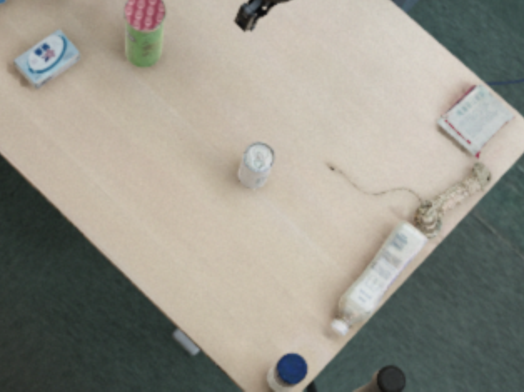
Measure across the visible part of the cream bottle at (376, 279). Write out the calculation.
Real size ≈ 20.5 cm
Endpoints: (343, 323), (415, 228)
Size in the image = sqrt((415 - 343)^2 + (323 - 228)^2) = 119 px
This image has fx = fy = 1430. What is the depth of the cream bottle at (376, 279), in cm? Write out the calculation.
Depth = focal length * real size / size in the image = 1430 * 20.5 / 119 = 246.3 cm
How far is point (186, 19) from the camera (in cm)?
260.7
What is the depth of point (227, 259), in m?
2.481
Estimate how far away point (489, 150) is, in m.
2.544
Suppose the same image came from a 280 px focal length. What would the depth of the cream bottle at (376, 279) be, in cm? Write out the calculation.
Depth = focal length * real size / size in the image = 280 * 20.5 / 119 = 48.2 cm
